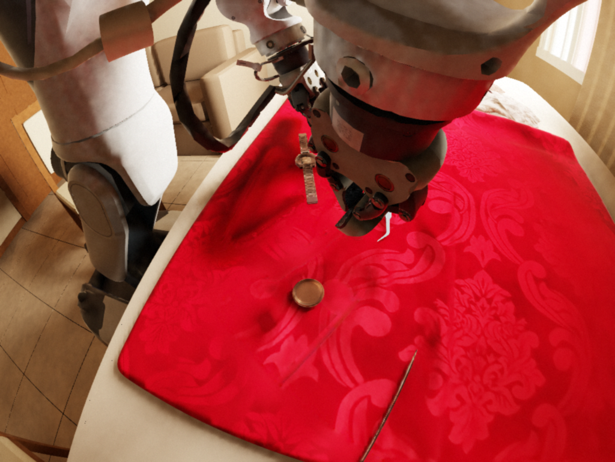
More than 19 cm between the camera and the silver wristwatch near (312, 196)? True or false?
true
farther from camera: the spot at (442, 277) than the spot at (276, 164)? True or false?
false
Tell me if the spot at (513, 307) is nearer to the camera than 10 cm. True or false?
false
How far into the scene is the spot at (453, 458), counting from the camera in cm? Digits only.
16.2
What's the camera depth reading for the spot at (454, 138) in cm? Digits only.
49.6
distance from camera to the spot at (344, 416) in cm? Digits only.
20.7
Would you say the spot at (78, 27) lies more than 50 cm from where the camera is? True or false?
false
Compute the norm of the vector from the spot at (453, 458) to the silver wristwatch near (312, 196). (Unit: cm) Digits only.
35.8
